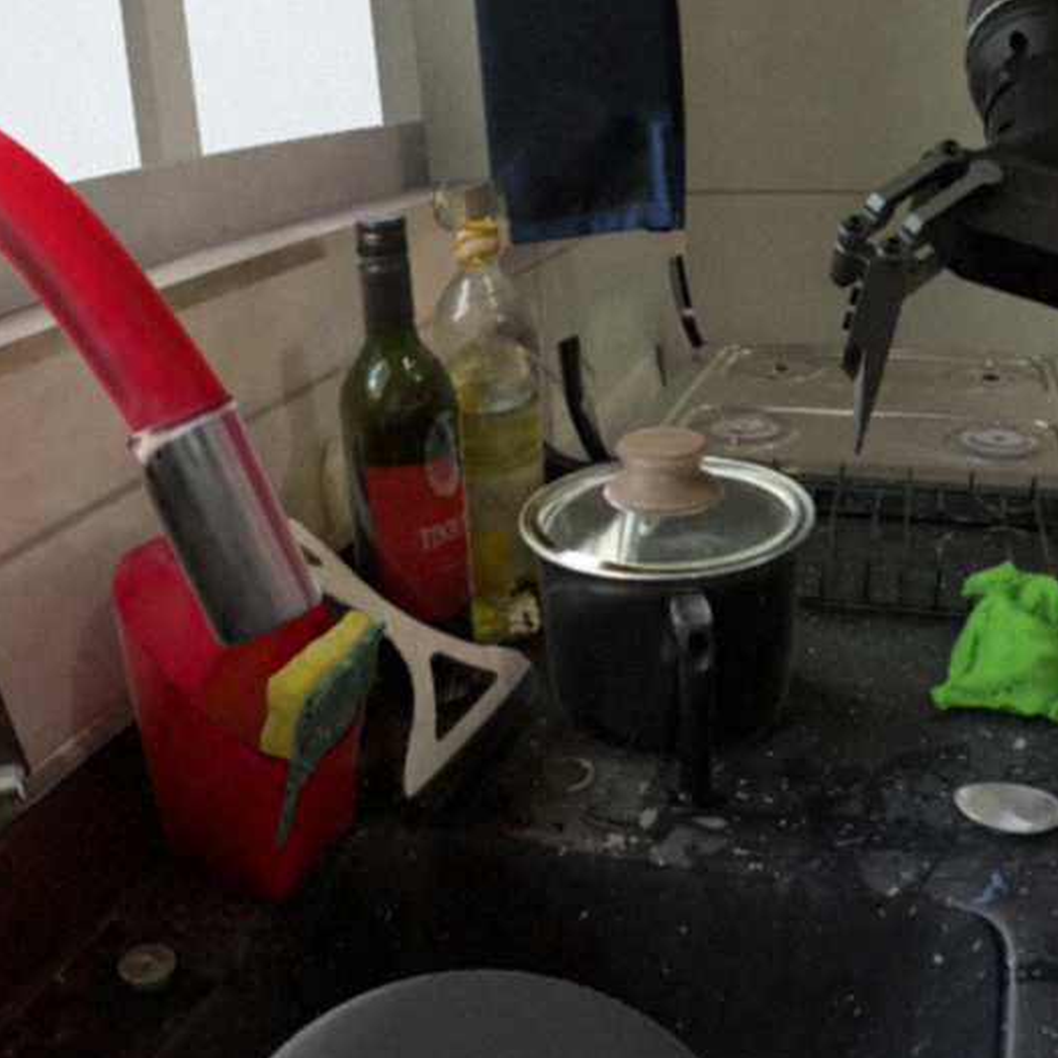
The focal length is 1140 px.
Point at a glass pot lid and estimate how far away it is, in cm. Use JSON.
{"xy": [737, 500], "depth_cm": 63.5}
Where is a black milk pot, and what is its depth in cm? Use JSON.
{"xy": [704, 650], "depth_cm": 55.5}
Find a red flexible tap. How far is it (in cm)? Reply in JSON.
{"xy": [211, 508], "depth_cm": 22.4}
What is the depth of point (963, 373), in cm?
129.4
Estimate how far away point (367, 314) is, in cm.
65.3
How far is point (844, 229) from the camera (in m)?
0.316
